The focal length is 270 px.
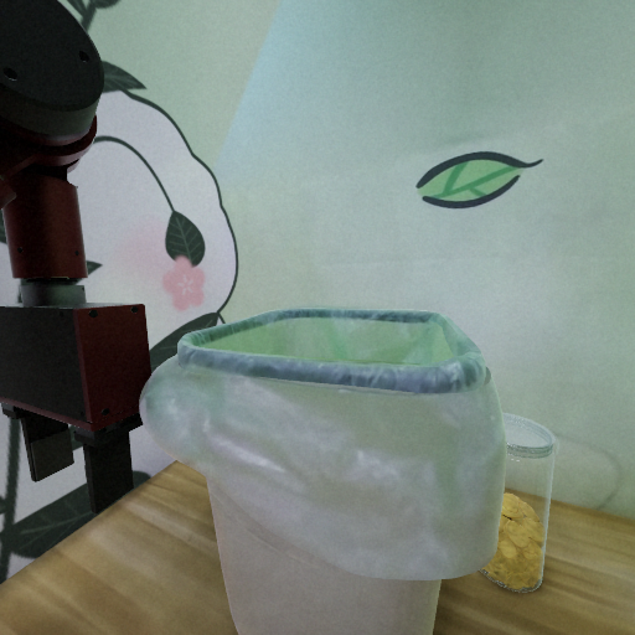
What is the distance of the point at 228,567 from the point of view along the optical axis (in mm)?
216

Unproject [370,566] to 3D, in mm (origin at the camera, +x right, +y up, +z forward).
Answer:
(23, -109, 119)

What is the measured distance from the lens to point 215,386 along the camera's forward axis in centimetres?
17.0

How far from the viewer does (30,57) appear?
12.8 cm

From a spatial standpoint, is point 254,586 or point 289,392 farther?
point 254,586

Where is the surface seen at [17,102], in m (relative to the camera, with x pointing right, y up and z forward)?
(-0.144, 0.103, 0.130)

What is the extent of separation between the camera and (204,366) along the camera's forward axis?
176 millimetres

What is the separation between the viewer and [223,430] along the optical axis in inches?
6.22

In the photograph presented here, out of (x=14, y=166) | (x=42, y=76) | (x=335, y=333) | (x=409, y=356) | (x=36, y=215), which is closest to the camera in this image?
(x=42, y=76)

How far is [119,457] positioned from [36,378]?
85mm

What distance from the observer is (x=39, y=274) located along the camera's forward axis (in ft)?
0.64

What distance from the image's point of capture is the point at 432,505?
0.406ft

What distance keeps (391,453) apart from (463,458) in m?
0.03

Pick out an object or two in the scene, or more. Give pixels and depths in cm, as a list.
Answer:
- trash bin (411, 430): 13.1 cm

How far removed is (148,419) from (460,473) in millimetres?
183

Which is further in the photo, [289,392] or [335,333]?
[335,333]

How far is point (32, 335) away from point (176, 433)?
0.446 feet

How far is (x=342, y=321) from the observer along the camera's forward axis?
356 millimetres
